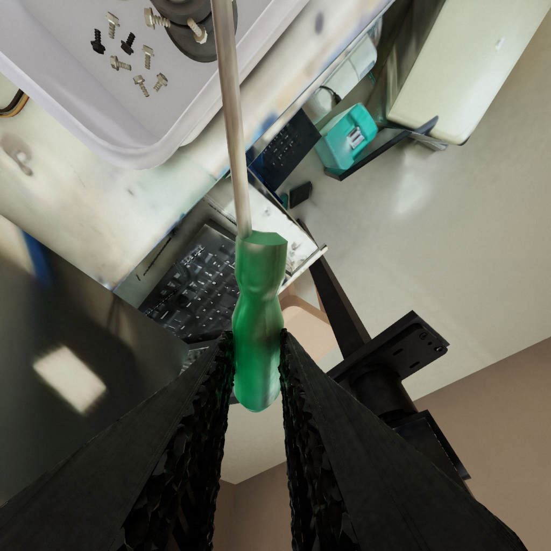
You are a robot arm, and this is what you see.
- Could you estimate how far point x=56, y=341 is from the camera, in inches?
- 6.9 in
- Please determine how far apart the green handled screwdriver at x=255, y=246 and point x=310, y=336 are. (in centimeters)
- 73.2 cm
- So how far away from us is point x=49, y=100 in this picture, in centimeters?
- 10.2 cm
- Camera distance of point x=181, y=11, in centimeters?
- 10.4 cm
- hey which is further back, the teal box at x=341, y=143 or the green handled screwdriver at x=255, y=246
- the teal box
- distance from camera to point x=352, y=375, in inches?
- 11.8 in
